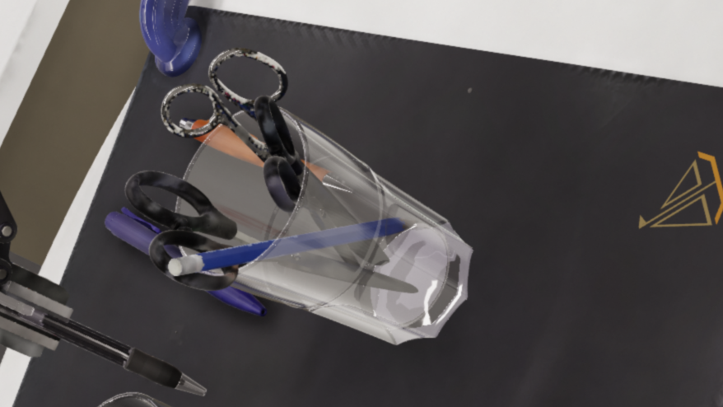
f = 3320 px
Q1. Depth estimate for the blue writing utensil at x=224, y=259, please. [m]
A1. I'd say 1.36 metres.

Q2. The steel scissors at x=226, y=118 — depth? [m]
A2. About 1.41 metres.

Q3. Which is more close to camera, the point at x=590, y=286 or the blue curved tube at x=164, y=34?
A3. I'd say the point at x=590, y=286.

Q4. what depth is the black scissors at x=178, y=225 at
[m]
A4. 1.38 metres or so.

